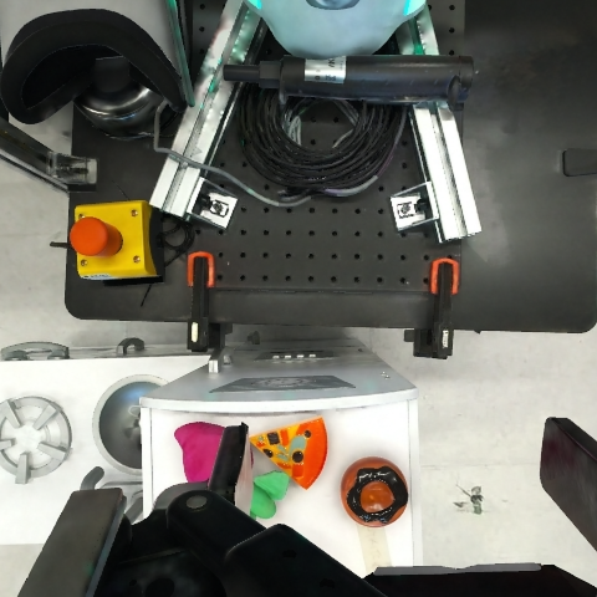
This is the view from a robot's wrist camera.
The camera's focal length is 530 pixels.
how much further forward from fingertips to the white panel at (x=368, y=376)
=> About 0.382m
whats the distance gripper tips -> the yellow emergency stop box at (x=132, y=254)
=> About 0.432m
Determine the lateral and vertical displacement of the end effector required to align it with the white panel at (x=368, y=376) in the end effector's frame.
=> 0.049m right, 0.115m down
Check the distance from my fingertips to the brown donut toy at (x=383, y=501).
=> About 0.324m
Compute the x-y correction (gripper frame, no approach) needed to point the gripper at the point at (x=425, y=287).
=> 0.115m right, 0.025m down
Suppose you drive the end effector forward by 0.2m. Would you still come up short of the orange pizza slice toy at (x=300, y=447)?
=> Yes
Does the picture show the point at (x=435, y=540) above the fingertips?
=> No
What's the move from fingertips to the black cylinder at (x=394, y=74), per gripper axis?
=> 0.068m right, 0.191m up, 0.386m forward
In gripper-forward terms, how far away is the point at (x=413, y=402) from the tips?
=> About 0.297m
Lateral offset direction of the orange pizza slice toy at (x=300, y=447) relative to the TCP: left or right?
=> Left
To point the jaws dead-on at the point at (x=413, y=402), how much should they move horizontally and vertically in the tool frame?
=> 0.078m right, 0.110m down
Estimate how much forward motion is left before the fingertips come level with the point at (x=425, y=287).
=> About 0.415m
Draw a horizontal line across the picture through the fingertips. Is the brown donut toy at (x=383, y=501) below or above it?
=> Below
